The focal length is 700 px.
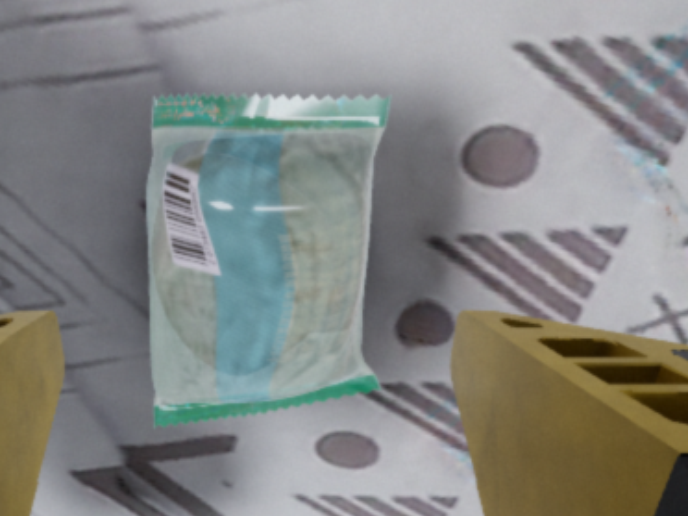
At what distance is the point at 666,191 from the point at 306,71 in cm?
8.8

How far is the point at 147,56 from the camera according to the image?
0.444ft

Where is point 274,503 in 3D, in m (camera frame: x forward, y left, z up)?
(0.204, 0.021, -0.072)

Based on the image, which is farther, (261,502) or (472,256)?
(261,502)

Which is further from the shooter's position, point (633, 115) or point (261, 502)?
point (261, 502)

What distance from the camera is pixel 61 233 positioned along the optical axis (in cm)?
15.5

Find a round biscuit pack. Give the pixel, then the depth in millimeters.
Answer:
(219, 226), 128 millimeters

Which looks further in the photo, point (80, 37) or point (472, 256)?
point (472, 256)

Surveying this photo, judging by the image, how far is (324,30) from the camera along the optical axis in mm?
134

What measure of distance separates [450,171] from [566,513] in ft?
0.27

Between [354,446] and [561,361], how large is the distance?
0.356 ft

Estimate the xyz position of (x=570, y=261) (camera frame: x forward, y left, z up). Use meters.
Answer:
(0.172, -0.052, -0.001)

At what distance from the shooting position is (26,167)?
0.15 m

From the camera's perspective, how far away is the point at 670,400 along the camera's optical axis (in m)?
0.09

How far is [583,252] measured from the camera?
171 millimetres

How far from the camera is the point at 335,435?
0.19 metres

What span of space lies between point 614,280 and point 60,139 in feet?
0.43

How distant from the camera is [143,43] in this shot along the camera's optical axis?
5.28 inches
